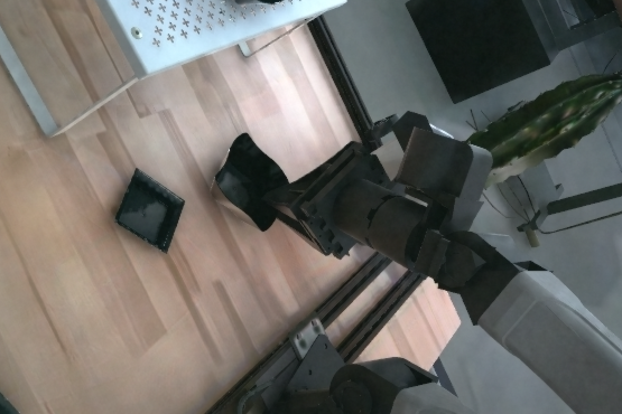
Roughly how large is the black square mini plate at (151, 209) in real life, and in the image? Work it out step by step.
Physical size ~ 6.2 cm
Edges: (124, 194), (177, 226)
Size in the image = sqrt((177 - 124)**2 + (226 - 194)**2) = 62 px
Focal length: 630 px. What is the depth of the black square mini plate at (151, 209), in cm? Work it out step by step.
Distance from the camera = focal length * physical size / size in the image = 630 * 6.2 / 62 = 63.0 cm
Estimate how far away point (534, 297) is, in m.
0.458
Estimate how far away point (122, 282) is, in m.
0.573
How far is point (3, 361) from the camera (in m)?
0.479
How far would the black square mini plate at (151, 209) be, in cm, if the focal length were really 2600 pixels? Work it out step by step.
Distance from the camera = focal length * physical size / size in the image = 2600 * 6.2 / 62 = 260.0 cm
